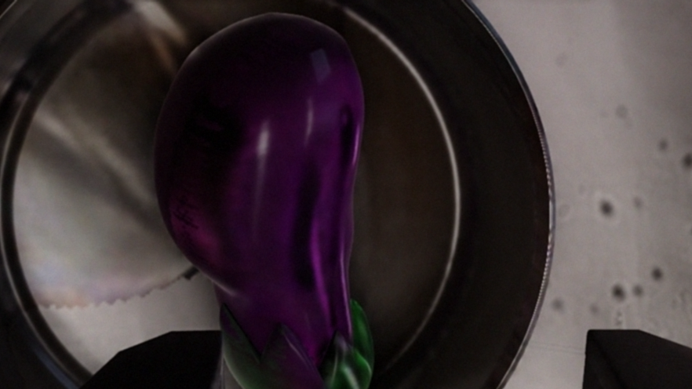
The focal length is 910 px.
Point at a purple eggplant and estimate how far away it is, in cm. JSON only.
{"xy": [224, 146], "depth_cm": 12.5}
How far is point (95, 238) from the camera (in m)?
0.156
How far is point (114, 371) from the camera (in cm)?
9.4
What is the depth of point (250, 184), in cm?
12.6
